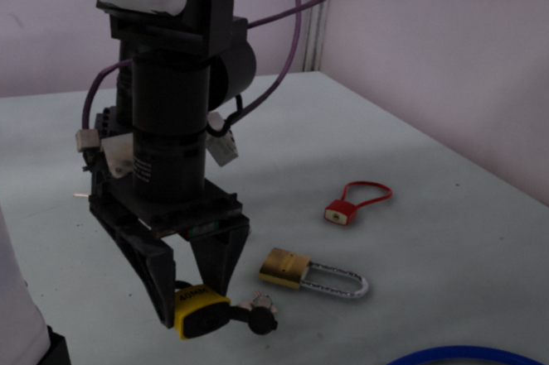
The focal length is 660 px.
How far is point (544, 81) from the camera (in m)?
0.91
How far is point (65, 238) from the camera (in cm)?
77.3
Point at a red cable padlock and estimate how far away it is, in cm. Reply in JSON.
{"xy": [337, 208], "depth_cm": 82.8}
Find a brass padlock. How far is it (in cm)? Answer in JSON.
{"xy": [279, 270], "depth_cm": 71.2}
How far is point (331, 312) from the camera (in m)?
0.68
